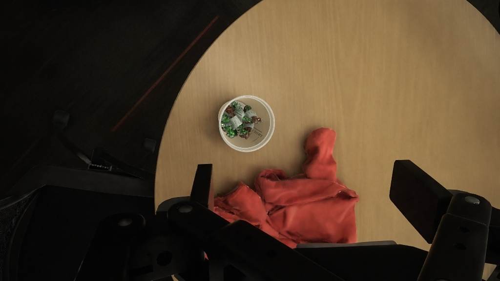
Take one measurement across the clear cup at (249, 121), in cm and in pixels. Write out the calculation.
True span ~ 9.2 cm
Edge pixels: (221, 136), (272, 110)
Span in the image = sqrt((272 - 221)**2 + (136 - 110)**2) = 57 px
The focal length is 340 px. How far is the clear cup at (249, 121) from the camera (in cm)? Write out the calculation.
Depth = focal length * true span / span in the image = 340 * 9.2 / 57 = 54.9 cm
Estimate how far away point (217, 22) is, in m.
1.320
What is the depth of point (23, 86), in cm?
119.8
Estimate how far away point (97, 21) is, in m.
1.219
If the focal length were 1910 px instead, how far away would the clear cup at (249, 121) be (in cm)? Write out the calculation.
Depth = focal length * true span / span in the image = 1910 * 9.2 / 57 = 308.3 cm
